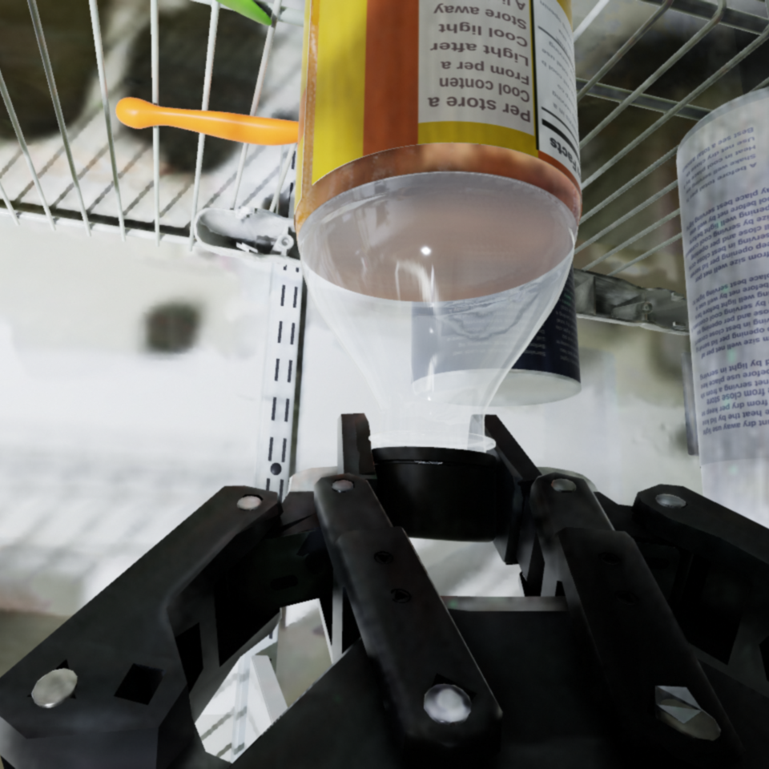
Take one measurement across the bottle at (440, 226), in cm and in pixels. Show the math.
Actual size: about 6.4 cm
Edge pixels: (293, 226), (578, 226)
Apparent size = 578 - 293 = 285 px
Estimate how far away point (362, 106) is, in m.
0.132
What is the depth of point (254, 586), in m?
0.117
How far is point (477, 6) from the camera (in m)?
0.131
